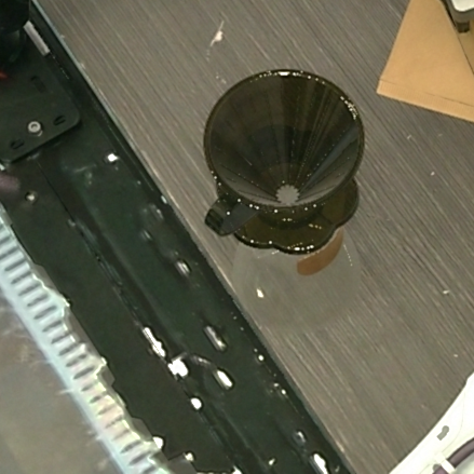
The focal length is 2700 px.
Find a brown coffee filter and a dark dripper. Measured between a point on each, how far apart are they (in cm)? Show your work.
Brown coffee filter: pixel (446, 87), depth ~ 186.9 cm
Dark dripper: pixel (308, 141), depth ~ 182.0 cm
Difference in the image plane ~ 10.3 cm
Depth difference = 186.9 - 182.0 = 4.9 cm
Distance = sqrt(difference in the image plane**2 + depth difference**2) = sqrt(10.3**2 + 4.9**2) = 11.4 cm
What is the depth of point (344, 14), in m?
2.056
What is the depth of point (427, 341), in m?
1.926
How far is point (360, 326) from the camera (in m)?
1.933
